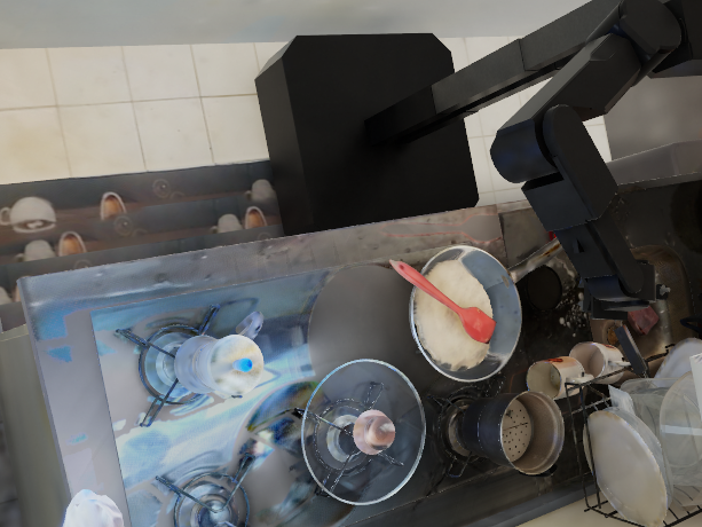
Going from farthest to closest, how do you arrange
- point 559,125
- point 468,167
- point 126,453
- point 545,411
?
point 468,167, point 545,411, point 126,453, point 559,125

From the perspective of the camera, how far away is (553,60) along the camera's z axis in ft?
5.813

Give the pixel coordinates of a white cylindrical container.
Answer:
(234, 363)

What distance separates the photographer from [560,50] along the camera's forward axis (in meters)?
1.719

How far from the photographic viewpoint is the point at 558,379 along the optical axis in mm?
1699

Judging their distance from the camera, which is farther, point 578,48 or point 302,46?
point 302,46

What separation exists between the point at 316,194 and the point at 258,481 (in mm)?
1120

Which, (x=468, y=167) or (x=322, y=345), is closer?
(x=322, y=345)

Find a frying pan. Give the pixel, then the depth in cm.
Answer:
(506, 317), 155.5 cm

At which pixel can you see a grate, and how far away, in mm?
(174, 489), 1273 mm

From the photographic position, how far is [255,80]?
2.487 metres

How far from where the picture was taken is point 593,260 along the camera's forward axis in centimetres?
122.3

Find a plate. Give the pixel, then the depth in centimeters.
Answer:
(636, 501), 137.6 centimeters

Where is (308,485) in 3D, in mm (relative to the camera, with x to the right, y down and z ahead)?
(-74, 386, 1395)

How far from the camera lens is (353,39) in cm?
243.7

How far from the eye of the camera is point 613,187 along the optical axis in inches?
46.79

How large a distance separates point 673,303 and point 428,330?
33.76 inches

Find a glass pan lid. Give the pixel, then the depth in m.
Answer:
[371, 432], 1.343 m

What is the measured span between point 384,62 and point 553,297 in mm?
1077

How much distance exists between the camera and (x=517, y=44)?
182.4 centimetres

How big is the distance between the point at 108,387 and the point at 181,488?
7.96 inches

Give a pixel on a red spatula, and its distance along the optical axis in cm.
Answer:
[470, 321], 149.7 cm

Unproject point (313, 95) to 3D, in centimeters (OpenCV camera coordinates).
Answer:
(-10.9, -48.5, 234.9)
